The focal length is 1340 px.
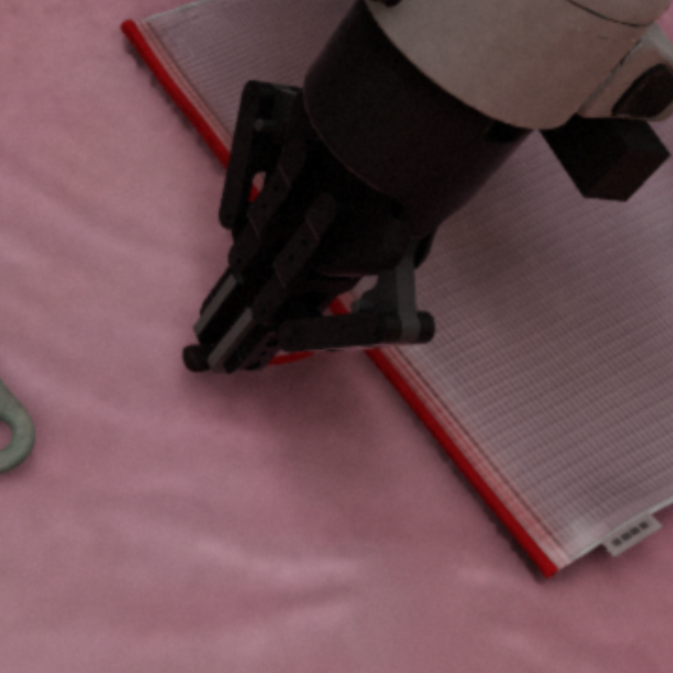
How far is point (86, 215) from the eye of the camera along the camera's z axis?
23.70 inches

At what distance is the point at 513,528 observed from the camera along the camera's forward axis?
53.5 cm

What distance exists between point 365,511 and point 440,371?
0.073 m

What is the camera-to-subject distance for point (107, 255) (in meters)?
0.592

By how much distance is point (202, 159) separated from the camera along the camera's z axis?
629 millimetres

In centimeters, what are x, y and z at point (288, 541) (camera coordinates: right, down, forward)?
(-1.9, 8.1, 53.0)

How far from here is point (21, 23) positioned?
66.0cm

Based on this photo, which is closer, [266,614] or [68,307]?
[266,614]

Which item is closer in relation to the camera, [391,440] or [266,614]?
[266,614]

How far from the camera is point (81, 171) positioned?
24.23 inches

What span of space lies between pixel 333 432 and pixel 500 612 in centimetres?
9.9

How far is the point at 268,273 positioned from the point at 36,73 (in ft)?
0.634

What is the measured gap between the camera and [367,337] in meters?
0.468

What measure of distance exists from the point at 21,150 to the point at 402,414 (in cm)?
21.7

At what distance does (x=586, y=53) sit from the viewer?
406mm

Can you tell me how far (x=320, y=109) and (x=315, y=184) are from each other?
0.156ft

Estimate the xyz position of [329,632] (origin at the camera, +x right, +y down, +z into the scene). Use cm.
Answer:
(-0.3, 11.3, 51.3)

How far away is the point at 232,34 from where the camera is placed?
2.185 feet

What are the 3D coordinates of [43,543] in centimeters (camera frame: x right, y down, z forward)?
(-11.3, 8.0, 51.6)

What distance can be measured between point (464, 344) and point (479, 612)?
0.119 meters
